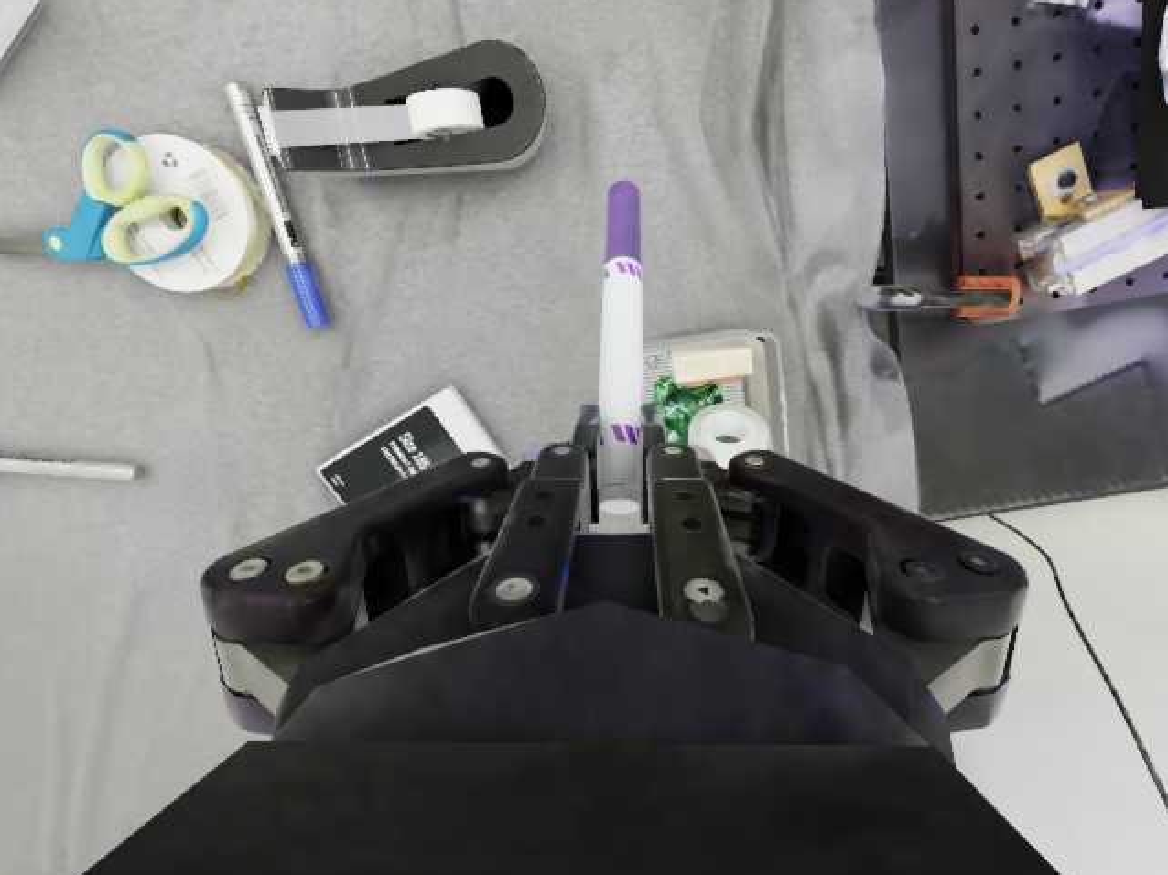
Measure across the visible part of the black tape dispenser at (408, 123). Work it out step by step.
Physical span ≈ 15.9 cm
Edge pixels: (270, 154), (545, 93)
Apparent span = √((545 − 270)² + (154 − 93)²) = 282 px
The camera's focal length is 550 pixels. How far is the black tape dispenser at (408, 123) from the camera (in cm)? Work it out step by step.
Depth = focal length × physical span / apparent span = 550 × 15.9 / 282 = 31.0 cm
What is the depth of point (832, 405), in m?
0.412
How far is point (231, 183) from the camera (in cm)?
35.7
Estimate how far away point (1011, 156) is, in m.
0.364
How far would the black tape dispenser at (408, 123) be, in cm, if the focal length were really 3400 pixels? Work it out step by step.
Depth = focal length × physical span / apparent span = 3400 × 15.9 / 282 = 191.7 cm
